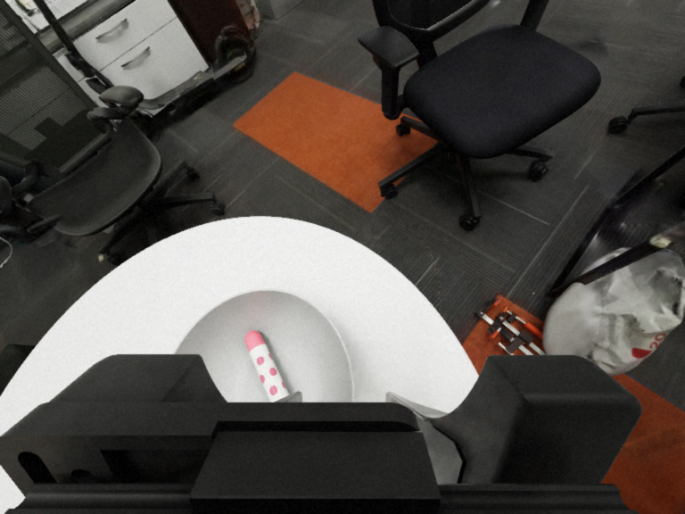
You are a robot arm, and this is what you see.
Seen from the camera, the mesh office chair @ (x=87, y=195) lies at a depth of 99.7 cm.
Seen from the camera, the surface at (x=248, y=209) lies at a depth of 136.8 cm.
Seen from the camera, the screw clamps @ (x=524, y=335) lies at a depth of 84.6 cm.
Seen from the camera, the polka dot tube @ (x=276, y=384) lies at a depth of 24.1 cm.
